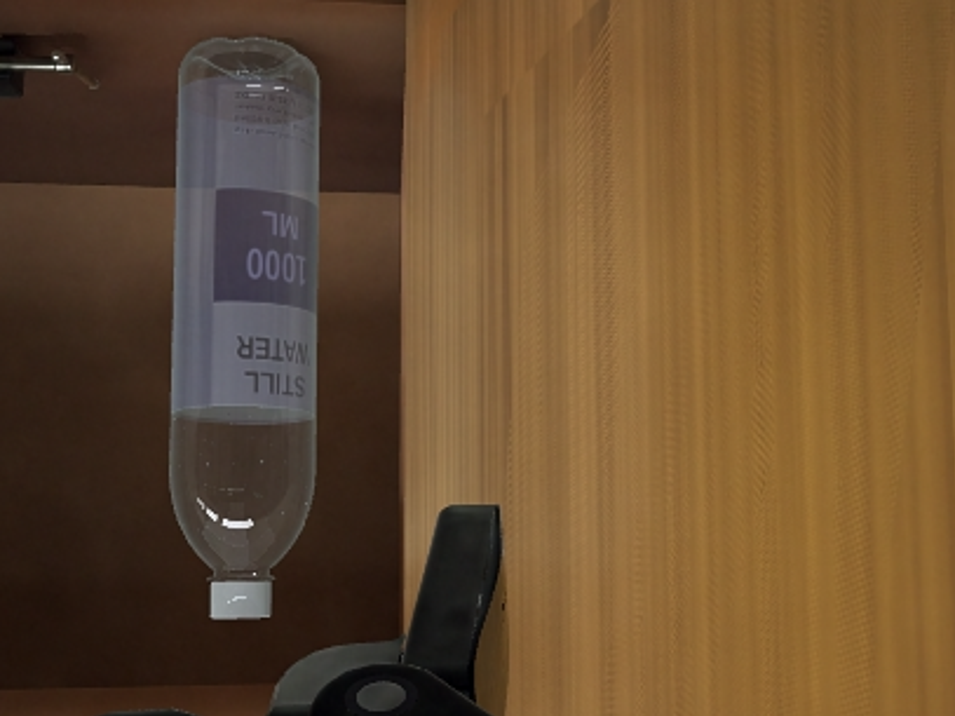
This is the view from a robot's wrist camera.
What's the end-to-end length of the water bottle @ (x=221, y=454)? In mm, please. Answer in JSON.
=> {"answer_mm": 271}
Let's figure out how wide the water bottle @ (x=221, y=454) is. In mm, please. Answer in JSON.
=> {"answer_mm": 70}
Give me the depth of the water bottle @ (x=221, y=454). In mm, please. Answer in JSON.
=> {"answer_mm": 666}
